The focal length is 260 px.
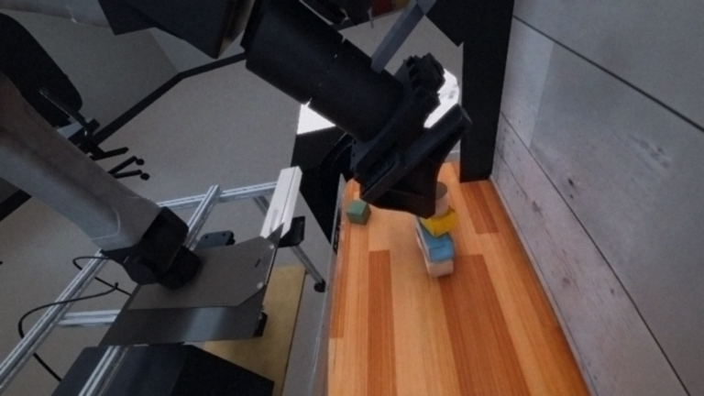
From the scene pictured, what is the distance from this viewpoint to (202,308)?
14.65 inches

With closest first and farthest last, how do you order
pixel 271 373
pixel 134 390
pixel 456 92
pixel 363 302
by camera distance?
1. pixel 363 302
2. pixel 134 390
3. pixel 271 373
4. pixel 456 92

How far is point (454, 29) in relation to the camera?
0.449 feet

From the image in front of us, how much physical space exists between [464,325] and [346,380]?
0.141 m

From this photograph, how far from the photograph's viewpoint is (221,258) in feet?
1.399

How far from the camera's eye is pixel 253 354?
0.701m

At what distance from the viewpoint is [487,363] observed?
0.260 m

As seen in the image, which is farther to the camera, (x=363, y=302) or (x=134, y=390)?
(x=134, y=390)

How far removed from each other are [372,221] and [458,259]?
0.143m

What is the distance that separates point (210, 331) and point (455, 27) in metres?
0.412

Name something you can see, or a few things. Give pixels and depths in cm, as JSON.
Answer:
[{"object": "yellow block", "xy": [432, 225], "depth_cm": 29.4}, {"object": "wooden arch block", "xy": [437, 269], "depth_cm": 32.2}, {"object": "green block", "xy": [354, 214], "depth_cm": 41.2}, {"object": "blue block", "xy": [439, 247], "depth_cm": 29.8}]

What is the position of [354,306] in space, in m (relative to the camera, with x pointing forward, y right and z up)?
(0.337, 0.003, -0.140)

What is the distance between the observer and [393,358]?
28.5 cm

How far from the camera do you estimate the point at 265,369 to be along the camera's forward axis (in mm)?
666

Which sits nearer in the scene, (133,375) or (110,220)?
(110,220)

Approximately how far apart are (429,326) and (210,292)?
1.010 ft

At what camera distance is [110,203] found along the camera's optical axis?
0.982 feet

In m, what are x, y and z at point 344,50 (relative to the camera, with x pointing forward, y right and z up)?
(0.176, -0.005, 0.099)
